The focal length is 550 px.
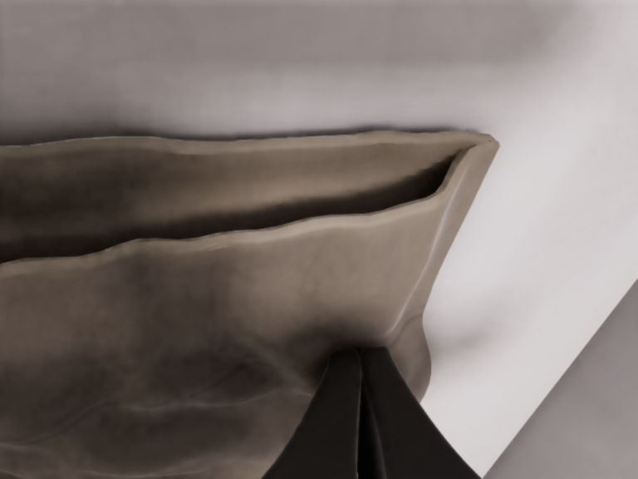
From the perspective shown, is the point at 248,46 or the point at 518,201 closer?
the point at 248,46

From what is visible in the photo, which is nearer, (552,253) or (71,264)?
(71,264)

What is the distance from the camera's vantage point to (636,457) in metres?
0.17

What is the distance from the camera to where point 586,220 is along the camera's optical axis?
0.12 metres

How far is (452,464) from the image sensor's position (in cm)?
7.2

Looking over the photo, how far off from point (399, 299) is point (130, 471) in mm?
66

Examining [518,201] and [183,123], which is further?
[518,201]

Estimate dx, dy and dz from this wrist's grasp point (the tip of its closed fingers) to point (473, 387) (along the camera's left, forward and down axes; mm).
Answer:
(-40, 52, 16)

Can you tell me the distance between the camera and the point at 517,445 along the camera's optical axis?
0.23 meters

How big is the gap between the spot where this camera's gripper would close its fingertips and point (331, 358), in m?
0.01

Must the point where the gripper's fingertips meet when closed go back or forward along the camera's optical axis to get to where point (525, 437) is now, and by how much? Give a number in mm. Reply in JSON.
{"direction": "forward", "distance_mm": 107}

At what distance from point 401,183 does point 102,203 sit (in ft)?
0.15

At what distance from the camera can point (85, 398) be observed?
0.10 metres

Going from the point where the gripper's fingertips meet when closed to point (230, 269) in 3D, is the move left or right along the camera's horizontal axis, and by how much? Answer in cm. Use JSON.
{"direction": "left", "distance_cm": 2.0}

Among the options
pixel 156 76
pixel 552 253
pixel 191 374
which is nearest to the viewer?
pixel 156 76

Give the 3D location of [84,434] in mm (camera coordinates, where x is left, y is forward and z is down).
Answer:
(43, 101, 35)

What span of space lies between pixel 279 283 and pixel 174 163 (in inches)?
0.98

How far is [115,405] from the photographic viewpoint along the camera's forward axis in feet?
0.33

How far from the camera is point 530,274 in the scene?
0.436ft

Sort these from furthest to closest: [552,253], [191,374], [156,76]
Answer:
1. [552,253]
2. [191,374]
3. [156,76]

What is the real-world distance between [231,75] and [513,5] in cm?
4.2

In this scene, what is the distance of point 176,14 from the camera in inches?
2.61

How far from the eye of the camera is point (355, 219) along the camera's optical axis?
0.255ft

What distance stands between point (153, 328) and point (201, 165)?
0.093ft

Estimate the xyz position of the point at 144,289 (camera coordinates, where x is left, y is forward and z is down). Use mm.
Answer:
(25, 81, 7)

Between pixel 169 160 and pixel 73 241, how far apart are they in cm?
2.0

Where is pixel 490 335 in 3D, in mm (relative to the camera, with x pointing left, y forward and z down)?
(-46, 148, 26)
